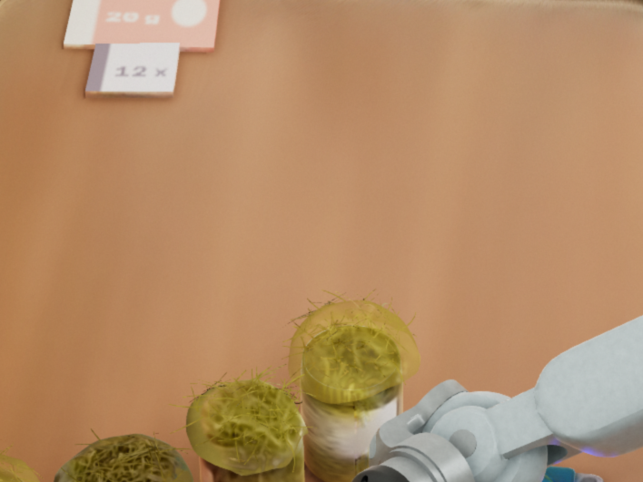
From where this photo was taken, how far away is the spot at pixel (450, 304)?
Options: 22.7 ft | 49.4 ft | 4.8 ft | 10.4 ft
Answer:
10.4 ft
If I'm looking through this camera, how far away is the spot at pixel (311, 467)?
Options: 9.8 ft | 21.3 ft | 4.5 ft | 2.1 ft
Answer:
9.8 ft
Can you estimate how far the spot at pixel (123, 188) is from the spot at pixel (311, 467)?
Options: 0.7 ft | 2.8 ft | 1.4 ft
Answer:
1.4 ft
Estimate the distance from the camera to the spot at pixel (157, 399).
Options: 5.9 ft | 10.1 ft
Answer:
10.1 ft
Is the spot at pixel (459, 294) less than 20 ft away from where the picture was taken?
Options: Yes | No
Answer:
Yes
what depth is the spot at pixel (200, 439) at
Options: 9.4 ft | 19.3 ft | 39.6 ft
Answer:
9.4 ft
